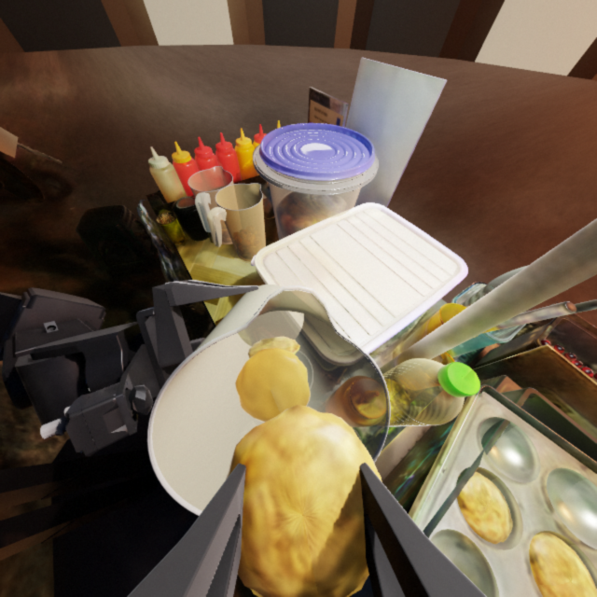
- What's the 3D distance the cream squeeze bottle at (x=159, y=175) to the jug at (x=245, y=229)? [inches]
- 11.0 inches
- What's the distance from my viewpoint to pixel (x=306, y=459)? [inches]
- Around 2.9 inches.
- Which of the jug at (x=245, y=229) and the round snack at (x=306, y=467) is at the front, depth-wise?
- It looks like the round snack is nearer.
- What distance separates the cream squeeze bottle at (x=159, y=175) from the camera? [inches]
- 20.8 inches, roughly.
